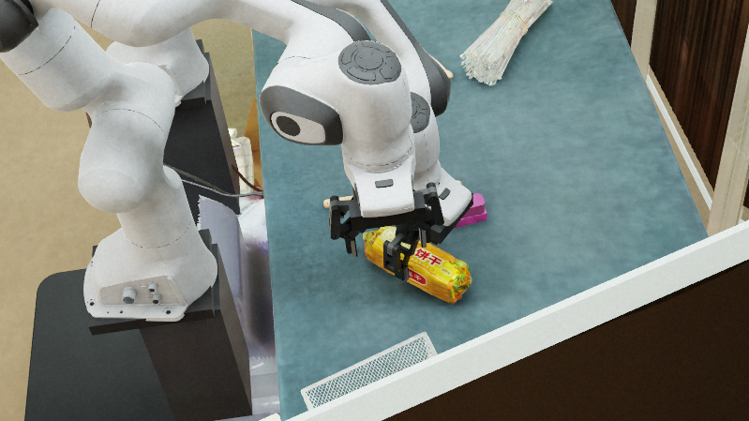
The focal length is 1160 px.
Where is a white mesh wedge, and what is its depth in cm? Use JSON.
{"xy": [427, 346], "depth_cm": 166.9}
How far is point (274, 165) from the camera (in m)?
2.093
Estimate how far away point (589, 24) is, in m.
2.231
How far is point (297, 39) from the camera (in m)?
1.398
